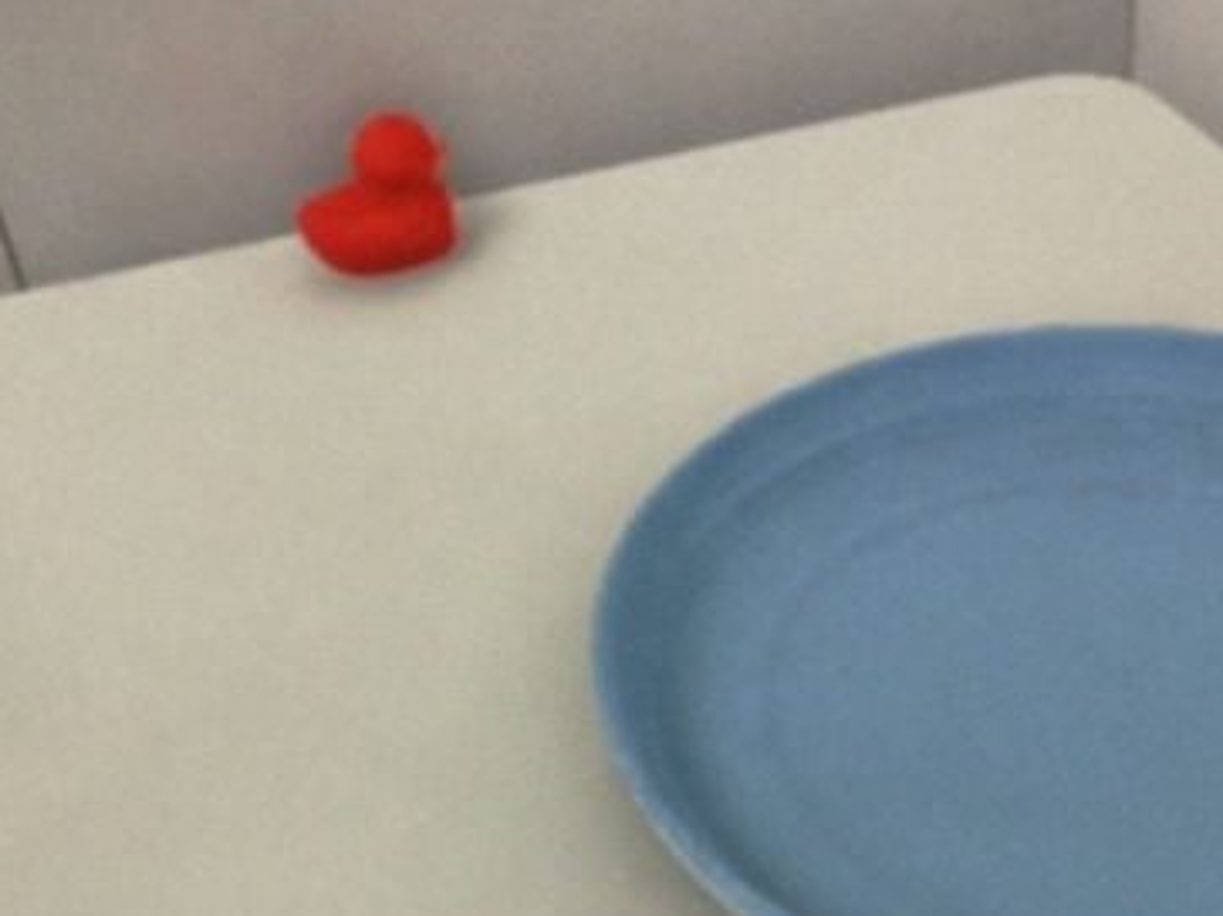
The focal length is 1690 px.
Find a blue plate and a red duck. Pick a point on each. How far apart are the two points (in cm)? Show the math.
Blue plate: pixel (967, 559), depth ≈ 36.9 cm
Red duck: pixel (390, 160), depth ≈ 51.7 cm
Gap in the image plane ≈ 18.0 cm
Depth gap = 51.7 - 36.9 = 14.8 cm
Straight-line distance = sqrt(gap in the image plane^2 + depth gap^2) = sqrt(18.0^2 + 14.8^2) = 23.3 cm
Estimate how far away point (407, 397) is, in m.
0.467
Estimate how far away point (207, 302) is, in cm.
53.2
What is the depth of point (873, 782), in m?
0.319
